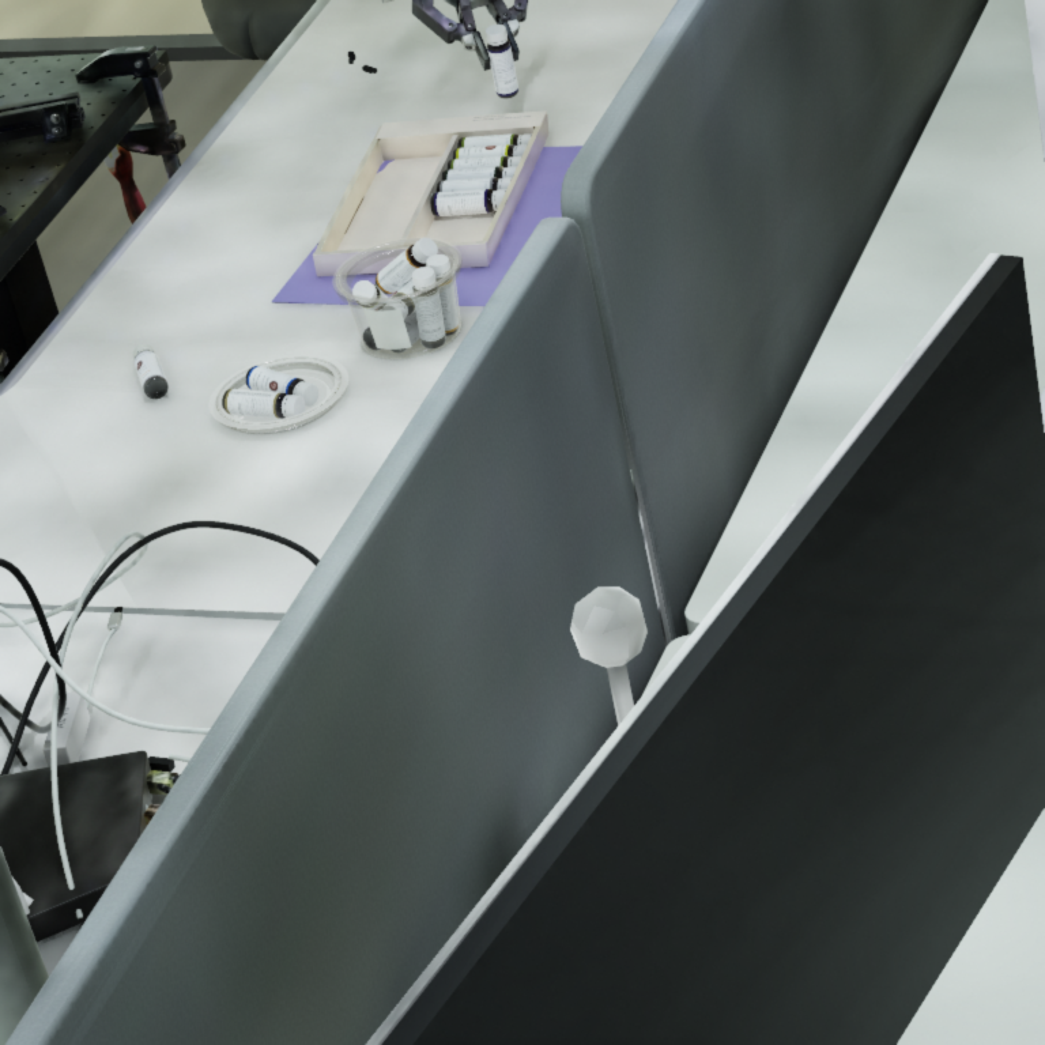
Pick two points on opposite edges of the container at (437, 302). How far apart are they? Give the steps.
Physical span ≈ 10.1 cm
Edge pixels: (351, 311), (455, 285)
Apparent span = √((455 - 351)² + (311 - 285)²) = 107 px
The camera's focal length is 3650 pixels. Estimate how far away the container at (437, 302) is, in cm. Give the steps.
Depth = focal length · physical span / apparent span = 3650 · 10.1 / 107 = 344.5 cm
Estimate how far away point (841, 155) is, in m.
3.40
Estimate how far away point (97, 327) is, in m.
3.62
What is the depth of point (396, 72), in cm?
399.8
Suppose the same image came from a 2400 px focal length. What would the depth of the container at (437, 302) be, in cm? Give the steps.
Depth = focal length · physical span / apparent span = 2400 · 10.1 / 107 = 226.5 cm
